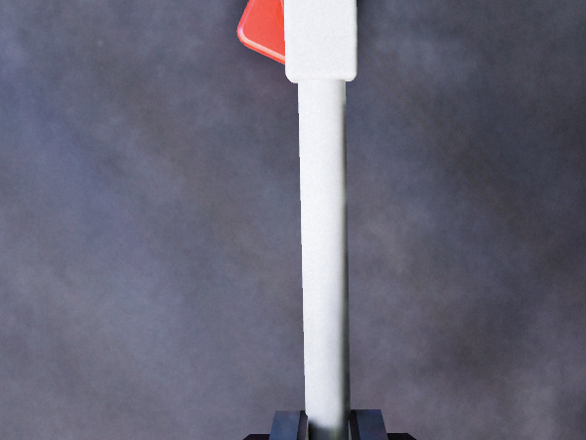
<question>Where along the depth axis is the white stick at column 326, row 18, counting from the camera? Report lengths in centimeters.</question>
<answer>about 13.5 centimeters</answer>
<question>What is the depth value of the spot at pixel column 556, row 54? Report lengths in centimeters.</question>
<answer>about 20.5 centimeters</answer>
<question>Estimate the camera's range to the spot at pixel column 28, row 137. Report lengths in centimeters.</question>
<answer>about 21.2 centimeters</answer>
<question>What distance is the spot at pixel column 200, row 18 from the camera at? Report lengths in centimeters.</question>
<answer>about 20.7 centimeters</answer>
